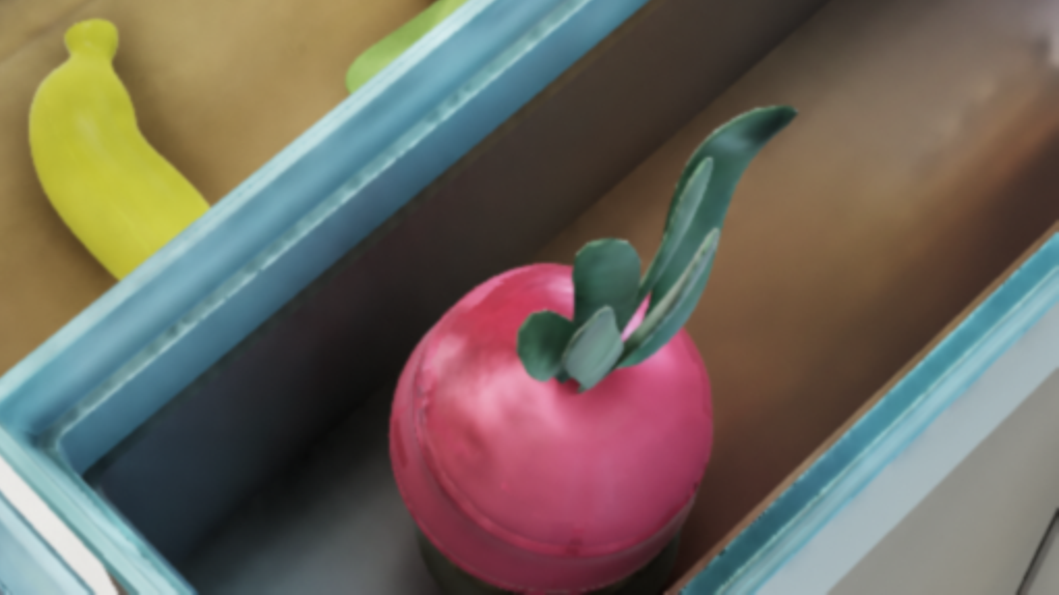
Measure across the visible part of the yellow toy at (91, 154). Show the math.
True span: about 3.0 cm
Edges: (40, 182), (138, 130)
Apparent span = sqrt((138 - 40)^2 + (182 - 130)^2) = 111 px
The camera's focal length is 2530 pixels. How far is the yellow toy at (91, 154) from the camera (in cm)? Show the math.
Distance from the camera = focal length * true span / apparent span = 2530 * 3.0 / 111 = 68.4 cm
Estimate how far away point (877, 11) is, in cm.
48.4
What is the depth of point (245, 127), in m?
0.706
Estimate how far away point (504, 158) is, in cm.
43.1
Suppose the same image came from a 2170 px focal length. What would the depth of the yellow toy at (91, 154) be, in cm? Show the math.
Distance from the camera = focal length * true span / apparent span = 2170 * 3.0 / 111 = 58.6 cm
